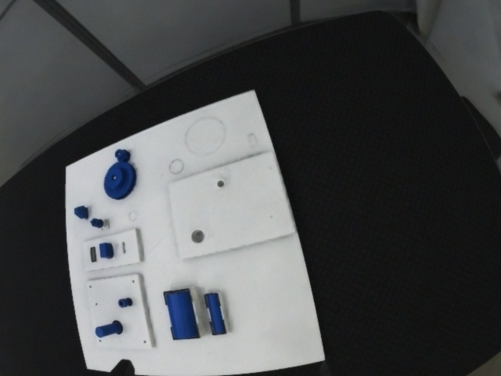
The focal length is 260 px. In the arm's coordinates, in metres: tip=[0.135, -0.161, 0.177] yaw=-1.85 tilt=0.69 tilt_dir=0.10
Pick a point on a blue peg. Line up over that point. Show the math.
Blue peg: at (112, 330)
Going straight down, the gripper lands at: (276, 299)
Gap right in the picture ≈ -0.223 m
Gap up in the picture ≈ -0.061 m
Picture right, in the arm's axes = (cos(yaw), sin(yaw)) = (cos(-1.85), sin(-1.85)) = (-0.276, -0.961)
Picture up, in the arm's axes = (-sin(yaw), cos(yaw)) = (0.961, -0.276)
Move = gap right · picture right + gap up · picture up = -0.223 · (-0.276, -0.961) + (-0.061) · (0.961, -0.276) = (0.003, 0.231) m
New position = tip + move = (0.135, -0.161) + (0.003, 0.231) = (0.138, 0.070) m
Length of the move = √(0.003² + 0.231²) = 0.231 m
Lined up to begin with (within 0.02 m)? 0.231 ≥ 0.02, so no
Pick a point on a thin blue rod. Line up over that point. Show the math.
Thin blue rod: at (218, 319)
Going straight down, the gripper lands at: (276, 299)
Gap right in the picture ≈ -0.069 m
Gap up in the picture ≈ -0.026 m
Picture right, in the arm's axes = (cos(yaw), sin(yaw)) = (cos(-1.85), sin(-1.85)) = (-0.276, -0.961)
Picture up, in the arm's axes = (-sin(yaw), cos(yaw)) = (0.961, -0.276)
Move = gap right · picture right + gap up · picture up = -0.069 · (-0.276, -0.961) + (-0.026) · (0.961, -0.276) = (-0.006, 0.073) m
New position = tip + move = (0.135, -0.161) + (-0.006, 0.073) = (0.129, -0.088) m
Length of the move = √((-0.006)² + 0.073²) = 0.073 m
Lined up to begin with (within 0.02 m)? 0.073 ≥ 0.02, so no
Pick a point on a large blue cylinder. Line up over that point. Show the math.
Large blue cylinder: at (179, 313)
Going straight down, the gripper lands at: (276, 299)
Gap right in the picture ≈ -0.112 m
Gap up in the picture ≈ -0.018 m
Picture right, in the arm's axes = (cos(yaw), sin(yaw)) = (cos(-1.85), sin(-1.85)) = (-0.276, -0.961)
Picture up, in the arm's axes = (-sin(yaw), cos(yaw)) = (0.961, -0.276)
Move = gap right · picture right + gap up · picture up = -0.112 · (-0.276, -0.961) + (-0.018) · (0.961, -0.276) = (0.014, 0.113) m
New position = tip + move = (0.135, -0.161) + (0.014, 0.113) = (0.149, -0.048) m
Length of the move = √(0.014² + 0.113²) = 0.114 m
Lined up to begin with (within 0.02 m)? 0.114 ≥ 0.02, so no
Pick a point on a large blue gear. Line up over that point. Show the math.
Large blue gear: at (127, 172)
Going straight down, the gripper lands at: (276, 299)
Gap right in the picture ≈ -0.220 m
Gap up in the picture ≈ 0.177 m
Picture right, in the arm's axes = (cos(yaw), sin(yaw)) = (cos(-1.85), sin(-1.85)) = (-0.276, -0.961)
Picture up, in the arm's axes = (-sin(yaw), cos(yaw)) = (0.961, -0.276)
Move = gap right · picture right + gap up · picture up = -0.220 · (-0.276, -0.961) + 0.177 · (0.961, -0.276) = (0.231, 0.163) m
New position = tip + move = (0.135, -0.161) + (0.231, 0.163) = (0.366, 0.002) m
Length of the move = √(0.231² + 0.163²) = 0.283 m
Lined up to begin with (within 0.02 m)? 0.283 ≥ 0.02, so no
